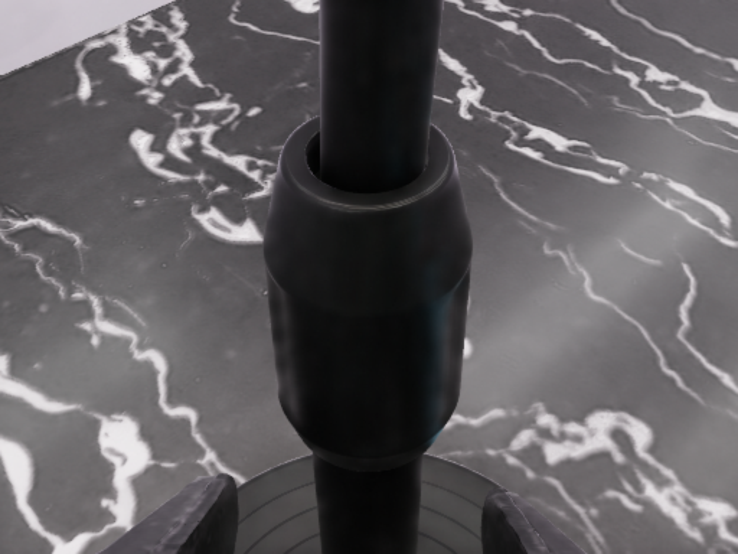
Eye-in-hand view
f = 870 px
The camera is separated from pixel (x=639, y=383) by 25.7 centimetres.
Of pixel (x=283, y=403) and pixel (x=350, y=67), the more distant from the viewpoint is pixel (x=283, y=403).
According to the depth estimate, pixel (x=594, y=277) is 28.5 centimetres from the camera.
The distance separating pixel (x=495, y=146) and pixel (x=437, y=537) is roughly 17.1 centimetres.
